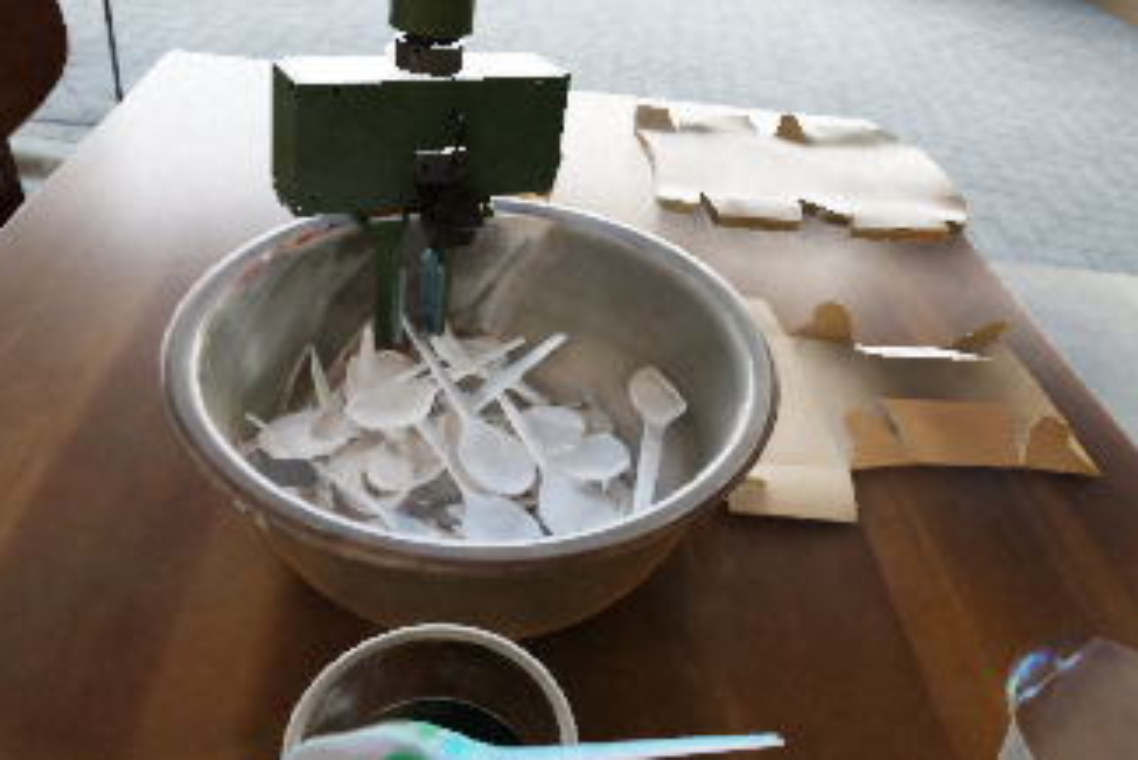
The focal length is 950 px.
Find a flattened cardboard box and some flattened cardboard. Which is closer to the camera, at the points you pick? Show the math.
Flattened cardboard box: pixel (947, 394), depth ≈ 69.7 cm
Flattened cardboard: pixel (814, 169), depth ≈ 98.7 cm
Depths: 69.7 < 98.7
Closer: flattened cardboard box
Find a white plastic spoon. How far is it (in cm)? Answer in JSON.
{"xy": [477, 436], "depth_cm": 51.6}
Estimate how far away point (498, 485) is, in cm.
48.9
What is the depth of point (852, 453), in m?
0.626
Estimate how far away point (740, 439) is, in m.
0.440
